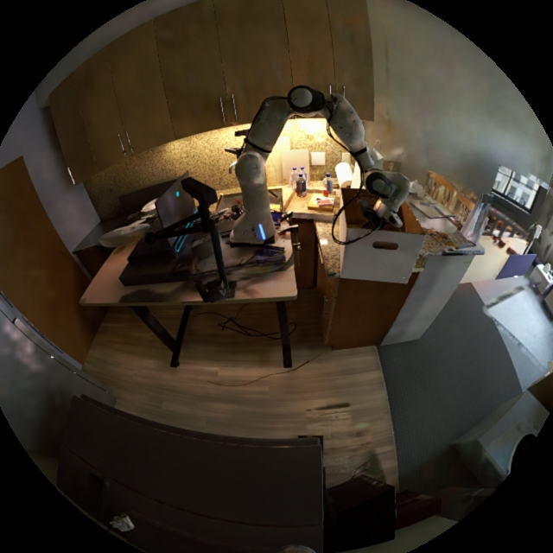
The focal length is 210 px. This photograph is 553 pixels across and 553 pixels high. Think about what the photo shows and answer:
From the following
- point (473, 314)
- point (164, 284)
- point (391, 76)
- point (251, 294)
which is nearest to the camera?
point (251, 294)

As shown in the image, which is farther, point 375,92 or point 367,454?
point 375,92

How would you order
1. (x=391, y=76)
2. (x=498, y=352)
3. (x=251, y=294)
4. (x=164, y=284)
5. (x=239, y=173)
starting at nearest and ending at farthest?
(x=239, y=173) < (x=251, y=294) < (x=164, y=284) < (x=391, y=76) < (x=498, y=352)

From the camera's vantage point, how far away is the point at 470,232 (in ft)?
2.431

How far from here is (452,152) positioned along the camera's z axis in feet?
4.345

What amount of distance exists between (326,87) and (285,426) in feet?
7.171

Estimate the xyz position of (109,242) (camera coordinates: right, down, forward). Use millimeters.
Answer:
(-1170, -239, 1137)

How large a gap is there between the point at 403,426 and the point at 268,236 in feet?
4.875

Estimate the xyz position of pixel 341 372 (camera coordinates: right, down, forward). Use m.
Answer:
(0.468, 0.692, 1.356)

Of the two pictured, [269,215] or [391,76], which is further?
[391,76]

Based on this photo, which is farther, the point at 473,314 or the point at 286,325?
the point at 473,314

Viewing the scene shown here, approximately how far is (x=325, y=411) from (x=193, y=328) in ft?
4.206

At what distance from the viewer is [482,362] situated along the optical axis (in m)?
1.103

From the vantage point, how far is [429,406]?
1024 mm

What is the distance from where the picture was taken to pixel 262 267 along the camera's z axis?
2.827 ft

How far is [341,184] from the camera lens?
4.572 ft

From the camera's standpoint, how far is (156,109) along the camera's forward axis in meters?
0.964

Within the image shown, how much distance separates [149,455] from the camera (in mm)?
465

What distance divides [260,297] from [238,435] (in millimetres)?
1043

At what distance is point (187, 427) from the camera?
1132 mm

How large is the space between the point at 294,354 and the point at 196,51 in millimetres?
2251

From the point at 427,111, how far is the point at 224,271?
7.006 ft

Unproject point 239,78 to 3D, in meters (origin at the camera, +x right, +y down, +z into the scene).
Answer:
(-0.228, -1.232, 0.883)
